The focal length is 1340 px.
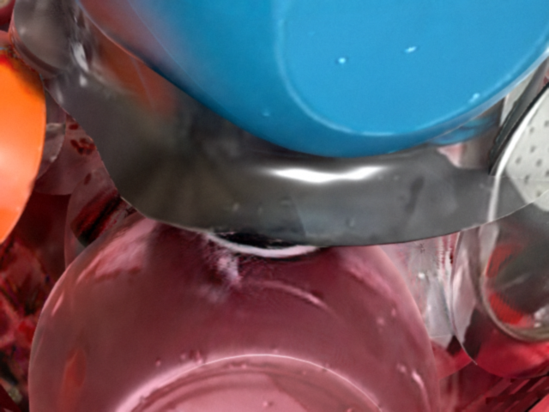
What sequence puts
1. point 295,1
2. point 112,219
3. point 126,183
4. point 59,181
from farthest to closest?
point 59,181 > point 112,219 > point 126,183 > point 295,1

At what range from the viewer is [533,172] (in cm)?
59.9

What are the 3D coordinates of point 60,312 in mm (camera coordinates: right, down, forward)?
(-90, 45, 568)

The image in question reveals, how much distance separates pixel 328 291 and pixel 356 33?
4.19 inches

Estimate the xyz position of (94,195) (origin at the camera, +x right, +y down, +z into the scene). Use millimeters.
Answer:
(-89, -5, 668)

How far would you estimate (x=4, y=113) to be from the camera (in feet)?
2.029

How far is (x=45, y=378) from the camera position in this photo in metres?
0.554

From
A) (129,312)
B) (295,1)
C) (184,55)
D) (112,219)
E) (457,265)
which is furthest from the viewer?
(112,219)

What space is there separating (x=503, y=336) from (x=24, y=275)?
0.261m

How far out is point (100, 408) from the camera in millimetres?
506

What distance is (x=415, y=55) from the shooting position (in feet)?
1.623

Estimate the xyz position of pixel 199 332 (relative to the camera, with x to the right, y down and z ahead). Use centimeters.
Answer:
(-2.8, 4.7, 50.0)

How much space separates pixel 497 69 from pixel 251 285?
12.6cm

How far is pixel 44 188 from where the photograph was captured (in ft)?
2.363

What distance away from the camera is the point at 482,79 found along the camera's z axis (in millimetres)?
517

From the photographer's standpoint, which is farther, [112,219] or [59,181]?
[59,181]

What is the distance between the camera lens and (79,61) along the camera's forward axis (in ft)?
2.043

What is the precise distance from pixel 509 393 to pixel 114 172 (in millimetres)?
266

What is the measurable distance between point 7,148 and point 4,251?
129 mm

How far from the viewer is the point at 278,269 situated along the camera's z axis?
1.723 feet

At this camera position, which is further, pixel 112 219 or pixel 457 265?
pixel 112 219

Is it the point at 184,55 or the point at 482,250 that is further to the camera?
the point at 482,250

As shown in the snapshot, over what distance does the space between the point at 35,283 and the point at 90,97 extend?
15.8 cm
